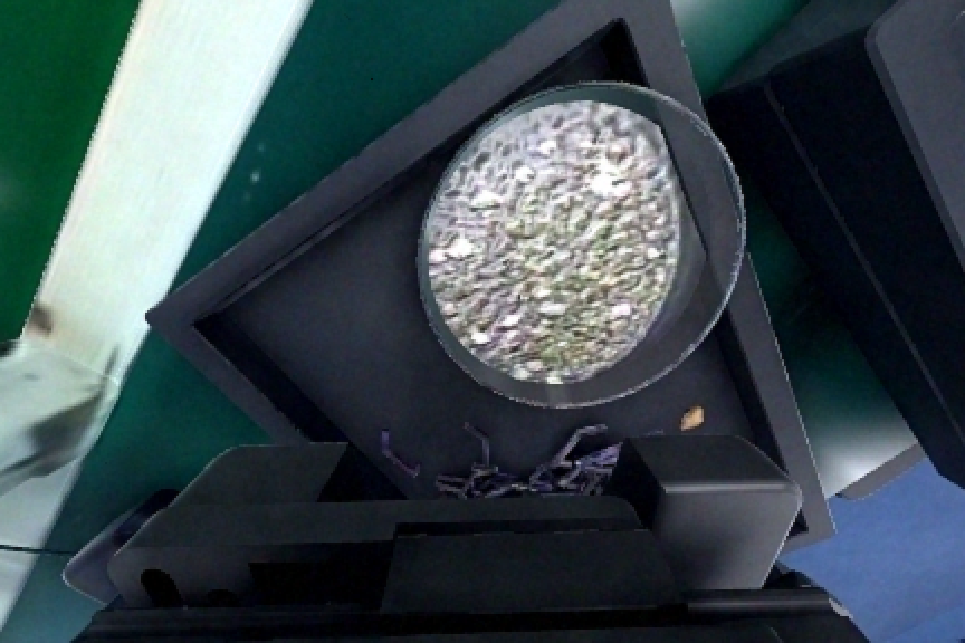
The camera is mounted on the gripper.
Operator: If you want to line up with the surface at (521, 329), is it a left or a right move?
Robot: Right for the surface at (521, 329).
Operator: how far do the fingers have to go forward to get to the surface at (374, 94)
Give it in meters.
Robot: Something like 0.050 m.
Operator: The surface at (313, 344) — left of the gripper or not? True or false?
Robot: True
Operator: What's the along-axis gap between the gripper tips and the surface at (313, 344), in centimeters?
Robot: 3.7 cm more.
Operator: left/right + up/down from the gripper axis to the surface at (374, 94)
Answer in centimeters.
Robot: Move the gripper 4.3 cm to the left and 16.4 cm up.
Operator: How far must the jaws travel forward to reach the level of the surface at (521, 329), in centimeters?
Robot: The surface at (521, 329): 1.9 cm.
